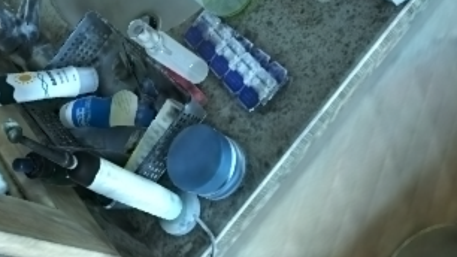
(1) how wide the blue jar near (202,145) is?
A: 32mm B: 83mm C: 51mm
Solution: B
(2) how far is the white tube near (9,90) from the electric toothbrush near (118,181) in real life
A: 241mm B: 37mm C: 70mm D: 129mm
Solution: A
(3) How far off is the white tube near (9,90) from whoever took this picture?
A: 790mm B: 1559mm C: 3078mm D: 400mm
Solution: A
